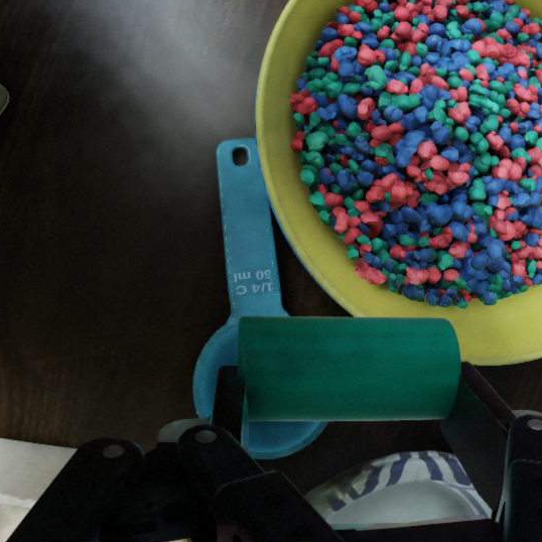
(1) How far into the scene is the green cylinder block located at (385,373), counting from the camera? Measure in cm. Leave out the unit.
Solution: 14.9
(2) What's the range from the camera to the point at (90,212)? Measure in cm. Leave out the unit.
Solution: 26.8
(3) Find the depth of the point at (382,171). Measure in cm. Leave out the unit.
Solution: 22.3
(4) Using depth, how far is the point at (327,529) from the green cylinder block located at (385,373)? Measure in cm. Leave out the unit.
Solution: 7.3
(5) Depth to the point at (453,529), please. Measure in cm. Leave out the unit.
Solution: 8.9
(6) Work out how far the point at (87,201) is from the camera's viewpoint. Measure in cm. Leave out the unit.
Solution: 26.8
(7) Depth of the point at (327,529) from the viewer? Measure in cm. Leave out the unit.
Solution: 8.0
